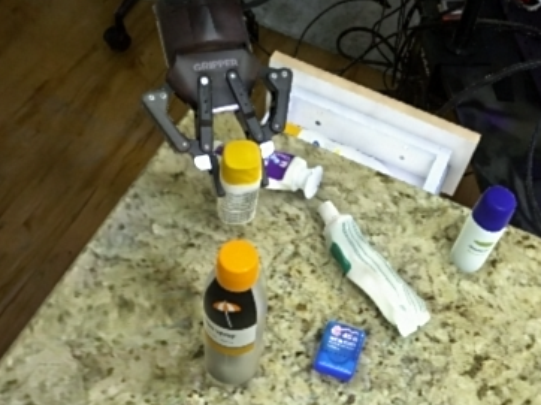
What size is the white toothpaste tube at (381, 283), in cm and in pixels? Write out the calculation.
True size ~ 14.4 cm
Edges: (328, 221), (418, 327)
Size in the image = sqrt((418 - 328)**2 + (327 - 221)**2) = 139 px
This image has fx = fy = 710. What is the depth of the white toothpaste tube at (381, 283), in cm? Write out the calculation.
Distance = focal length * true size / size in the image = 710 * 14.4 / 139 = 73.6 cm
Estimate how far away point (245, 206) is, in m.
0.662
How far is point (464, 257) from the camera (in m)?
0.757
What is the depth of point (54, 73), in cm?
190.1
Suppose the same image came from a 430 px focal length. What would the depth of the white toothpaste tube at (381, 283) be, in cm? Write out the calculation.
Distance = focal length * true size / size in the image = 430 * 14.4 / 139 = 44.5 cm
